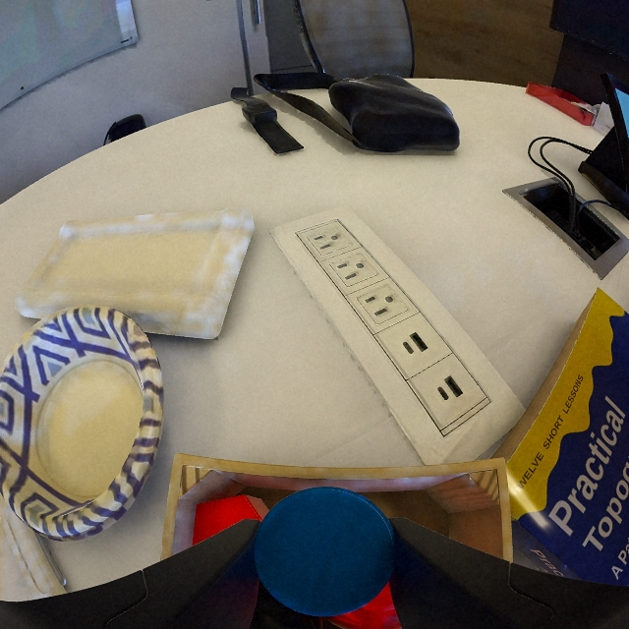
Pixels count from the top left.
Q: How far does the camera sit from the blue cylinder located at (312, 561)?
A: 5.0 centimeters
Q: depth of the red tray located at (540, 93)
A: 69.7 centimeters
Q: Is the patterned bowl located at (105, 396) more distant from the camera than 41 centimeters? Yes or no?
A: No
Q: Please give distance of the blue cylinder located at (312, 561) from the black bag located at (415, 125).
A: 42.6 centimeters
